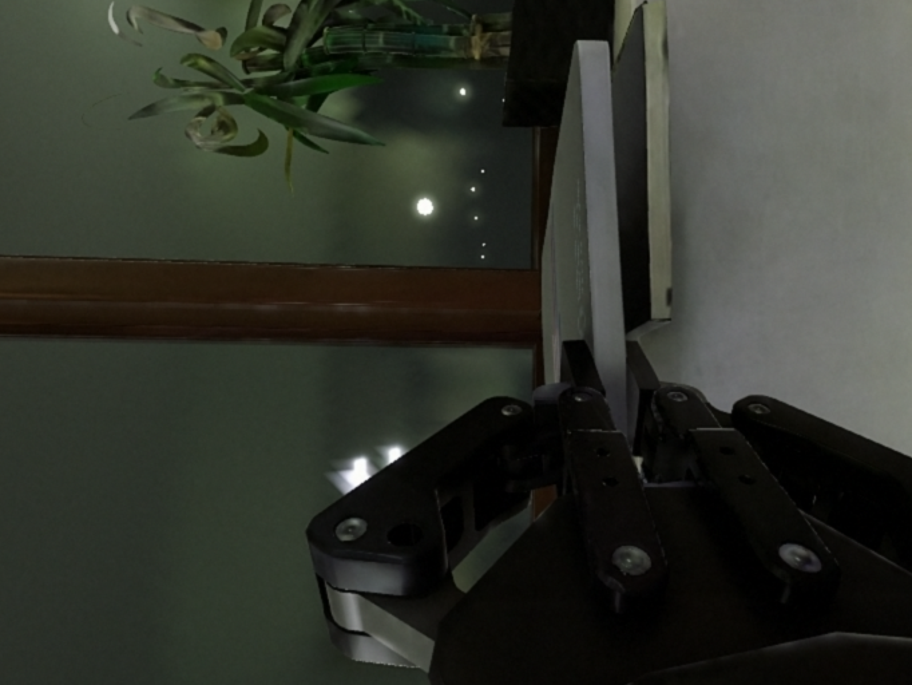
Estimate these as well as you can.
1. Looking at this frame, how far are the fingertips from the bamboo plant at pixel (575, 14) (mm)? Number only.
284
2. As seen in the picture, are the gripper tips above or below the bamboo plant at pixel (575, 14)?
below
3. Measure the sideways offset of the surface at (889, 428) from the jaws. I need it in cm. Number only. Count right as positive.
+18.2
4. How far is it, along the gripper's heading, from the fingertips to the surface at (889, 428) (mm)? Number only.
78
